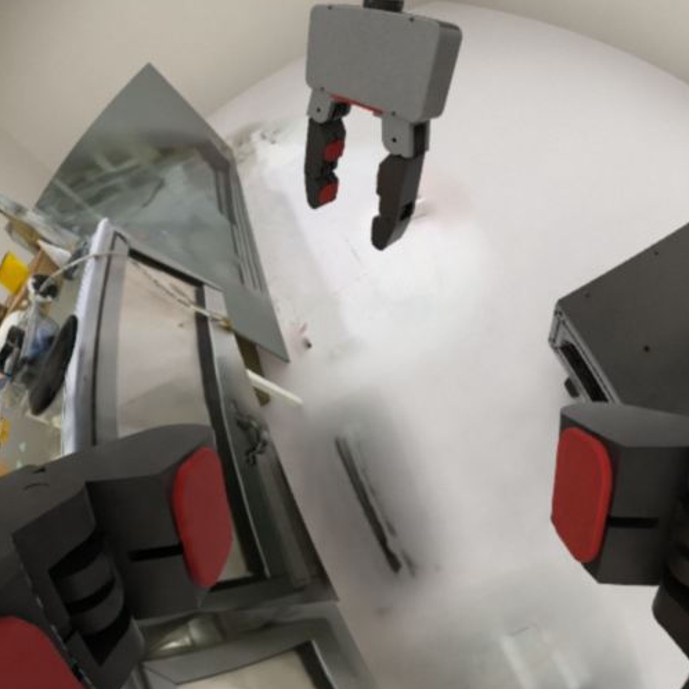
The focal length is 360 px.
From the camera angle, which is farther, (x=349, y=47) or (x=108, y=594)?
(x=349, y=47)

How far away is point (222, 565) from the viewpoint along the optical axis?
0.269 feet

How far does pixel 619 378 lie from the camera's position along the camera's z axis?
0.458m

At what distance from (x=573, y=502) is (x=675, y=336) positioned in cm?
62.2

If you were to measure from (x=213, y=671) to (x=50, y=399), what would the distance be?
1.175ft

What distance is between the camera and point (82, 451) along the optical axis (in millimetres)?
75

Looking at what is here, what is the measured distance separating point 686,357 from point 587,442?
0.618 meters

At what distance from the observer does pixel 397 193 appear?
0.385 metres

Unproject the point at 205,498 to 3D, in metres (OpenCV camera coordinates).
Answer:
(-0.036, 0.039, 0.081)

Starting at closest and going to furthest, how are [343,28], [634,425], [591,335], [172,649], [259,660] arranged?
[634,425]
[172,649]
[259,660]
[343,28]
[591,335]

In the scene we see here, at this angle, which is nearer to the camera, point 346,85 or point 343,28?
point 343,28

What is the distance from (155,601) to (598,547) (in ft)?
0.347

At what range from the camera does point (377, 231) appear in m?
0.451

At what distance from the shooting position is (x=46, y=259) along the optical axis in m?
0.468

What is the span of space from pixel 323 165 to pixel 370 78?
16.3 centimetres

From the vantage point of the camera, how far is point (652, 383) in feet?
1.398

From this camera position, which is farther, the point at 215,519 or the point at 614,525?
the point at 215,519

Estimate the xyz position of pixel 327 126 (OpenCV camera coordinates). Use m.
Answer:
(-0.027, -0.282, 0.405)

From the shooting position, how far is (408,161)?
35.2cm

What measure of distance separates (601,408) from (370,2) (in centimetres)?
39.5

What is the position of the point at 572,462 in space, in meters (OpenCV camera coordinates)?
(0.060, 0.032, 0.078)

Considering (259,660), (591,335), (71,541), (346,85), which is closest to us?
(71,541)

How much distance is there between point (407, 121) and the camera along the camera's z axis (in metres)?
0.312
